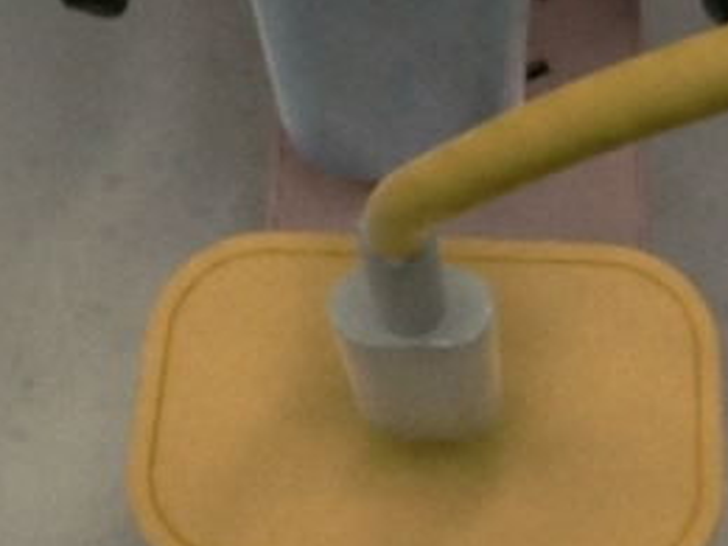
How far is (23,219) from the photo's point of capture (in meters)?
0.184

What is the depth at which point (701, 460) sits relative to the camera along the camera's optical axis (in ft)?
0.295

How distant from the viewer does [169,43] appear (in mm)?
195

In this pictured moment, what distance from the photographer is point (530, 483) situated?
0.090 metres

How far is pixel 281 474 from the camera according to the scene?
0.303ft

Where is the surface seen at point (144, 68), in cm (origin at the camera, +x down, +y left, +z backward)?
(-2.9, 3.1, -19.3)

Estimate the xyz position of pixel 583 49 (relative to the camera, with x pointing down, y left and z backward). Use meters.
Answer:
(-0.027, -0.027, -0.156)

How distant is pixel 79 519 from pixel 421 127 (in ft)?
0.222

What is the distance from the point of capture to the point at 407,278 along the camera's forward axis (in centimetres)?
7.0

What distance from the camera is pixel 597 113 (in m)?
0.053

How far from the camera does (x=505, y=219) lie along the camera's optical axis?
147 millimetres
